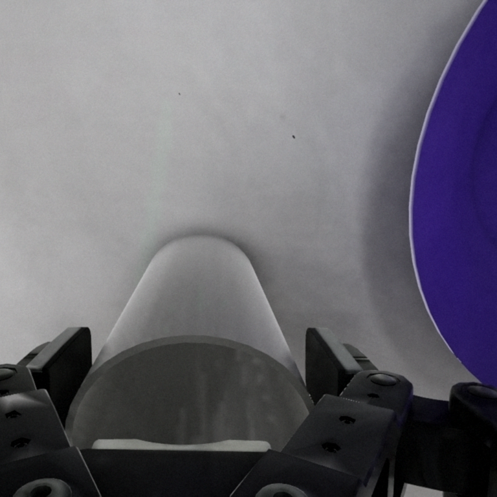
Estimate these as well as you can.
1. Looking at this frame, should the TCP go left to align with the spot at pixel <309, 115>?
No.
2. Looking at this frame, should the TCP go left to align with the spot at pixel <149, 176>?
Yes.
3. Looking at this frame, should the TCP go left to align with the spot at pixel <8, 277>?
Yes.
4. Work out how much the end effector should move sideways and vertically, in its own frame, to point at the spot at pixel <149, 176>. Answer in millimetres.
Left: 22 millimetres, then up: 61 millimetres.
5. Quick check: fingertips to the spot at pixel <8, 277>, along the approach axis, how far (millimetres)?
61 millimetres.
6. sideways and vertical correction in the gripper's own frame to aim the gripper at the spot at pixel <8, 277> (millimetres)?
Left: 90 millimetres, then up: 14 millimetres.
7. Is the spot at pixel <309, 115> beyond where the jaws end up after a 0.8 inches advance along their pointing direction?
Yes.
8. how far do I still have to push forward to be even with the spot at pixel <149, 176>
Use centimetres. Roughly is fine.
5 centimetres.
